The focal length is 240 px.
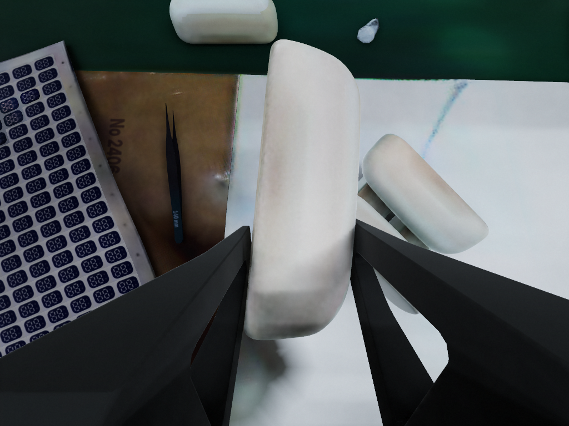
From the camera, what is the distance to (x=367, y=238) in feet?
0.25

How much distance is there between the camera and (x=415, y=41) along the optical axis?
270 mm

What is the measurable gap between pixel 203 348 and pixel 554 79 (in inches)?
16.71

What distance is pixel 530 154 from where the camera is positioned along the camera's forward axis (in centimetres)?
25.7

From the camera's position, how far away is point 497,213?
0.25 metres

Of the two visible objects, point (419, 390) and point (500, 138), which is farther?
point (500, 138)

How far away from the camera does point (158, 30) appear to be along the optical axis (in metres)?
0.27

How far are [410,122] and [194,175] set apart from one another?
23.4 cm

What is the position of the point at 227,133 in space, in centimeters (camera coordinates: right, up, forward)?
(-5.9, 8.3, 25.1)

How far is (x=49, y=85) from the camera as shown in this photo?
0.25 m

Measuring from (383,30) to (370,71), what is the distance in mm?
52

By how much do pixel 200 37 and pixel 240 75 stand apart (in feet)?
0.18

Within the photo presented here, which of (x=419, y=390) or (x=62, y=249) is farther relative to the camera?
(x=62, y=249)

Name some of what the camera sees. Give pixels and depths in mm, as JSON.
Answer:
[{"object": "white capsule", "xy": [317, 165], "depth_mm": 79}, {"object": "small white scrap", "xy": [371, 27], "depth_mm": 266}, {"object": "black tweezers", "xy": [174, 189], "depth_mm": 235}]

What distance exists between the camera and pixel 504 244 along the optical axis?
0.810ft

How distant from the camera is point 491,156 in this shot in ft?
0.84

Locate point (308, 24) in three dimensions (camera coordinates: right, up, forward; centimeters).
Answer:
(2.7, 21.1, 27.0)

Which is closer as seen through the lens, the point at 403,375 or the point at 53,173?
the point at 403,375
